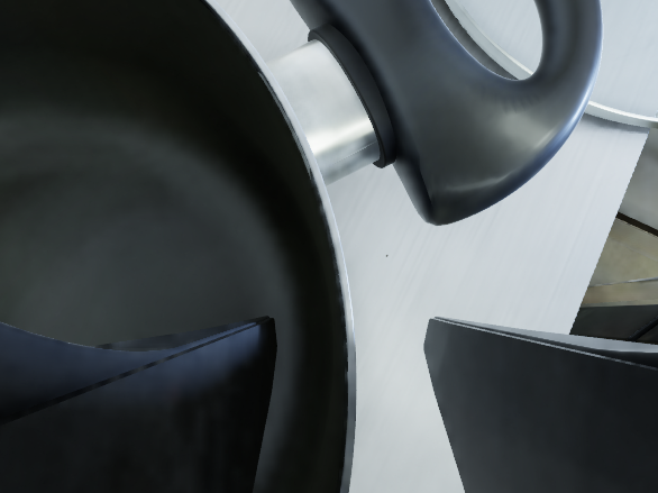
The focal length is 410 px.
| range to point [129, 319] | 181 millimetres |
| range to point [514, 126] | 84 millimetres |
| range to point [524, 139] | 84 millimetres |
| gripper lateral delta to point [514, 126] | right by 33 millimetres |
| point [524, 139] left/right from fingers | right by 35 millimetres |
